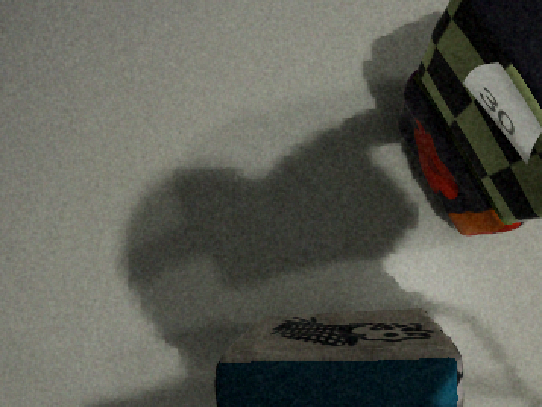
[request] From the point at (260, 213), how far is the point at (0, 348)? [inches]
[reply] 8.8
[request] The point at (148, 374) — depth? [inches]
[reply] 10.9
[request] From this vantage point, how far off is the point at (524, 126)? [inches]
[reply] 3.6
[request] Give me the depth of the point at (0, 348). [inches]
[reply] 11.8
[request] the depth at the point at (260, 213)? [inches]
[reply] 10.6
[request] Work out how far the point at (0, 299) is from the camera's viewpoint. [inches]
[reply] 11.8
